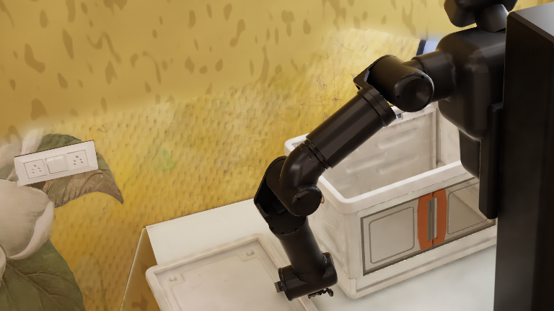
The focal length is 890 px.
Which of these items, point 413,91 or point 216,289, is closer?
point 413,91

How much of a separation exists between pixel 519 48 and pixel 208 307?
106.3 centimetres

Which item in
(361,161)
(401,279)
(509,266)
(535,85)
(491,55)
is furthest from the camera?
(361,161)

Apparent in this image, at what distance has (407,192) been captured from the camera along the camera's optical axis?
7.020 feet

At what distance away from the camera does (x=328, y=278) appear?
1936 millimetres

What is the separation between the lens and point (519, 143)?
67.02 inches

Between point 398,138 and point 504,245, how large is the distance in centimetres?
68.1

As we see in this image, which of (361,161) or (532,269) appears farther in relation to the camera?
(361,161)

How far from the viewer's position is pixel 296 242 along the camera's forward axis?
6.051 feet

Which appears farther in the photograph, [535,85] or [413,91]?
[413,91]

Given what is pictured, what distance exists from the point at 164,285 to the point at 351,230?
554mm

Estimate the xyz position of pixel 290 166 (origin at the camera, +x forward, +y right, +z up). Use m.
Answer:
(1.760, 0.026, -0.022)

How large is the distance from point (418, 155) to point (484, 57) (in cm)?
86.5

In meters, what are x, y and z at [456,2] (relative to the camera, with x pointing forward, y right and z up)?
(1.800, 0.363, 0.311)

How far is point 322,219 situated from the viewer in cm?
224.8

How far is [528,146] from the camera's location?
1.674 metres

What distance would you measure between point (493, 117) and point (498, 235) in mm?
289

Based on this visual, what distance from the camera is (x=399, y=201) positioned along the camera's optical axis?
2.154 m

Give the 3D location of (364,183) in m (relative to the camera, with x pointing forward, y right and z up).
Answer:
(2.522, 0.249, -0.081)

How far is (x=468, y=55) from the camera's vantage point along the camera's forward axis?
1.730m

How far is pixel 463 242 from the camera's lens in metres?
2.323

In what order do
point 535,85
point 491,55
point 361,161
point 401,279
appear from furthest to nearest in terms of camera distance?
point 361,161, point 401,279, point 491,55, point 535,85

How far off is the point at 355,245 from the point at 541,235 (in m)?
0.541
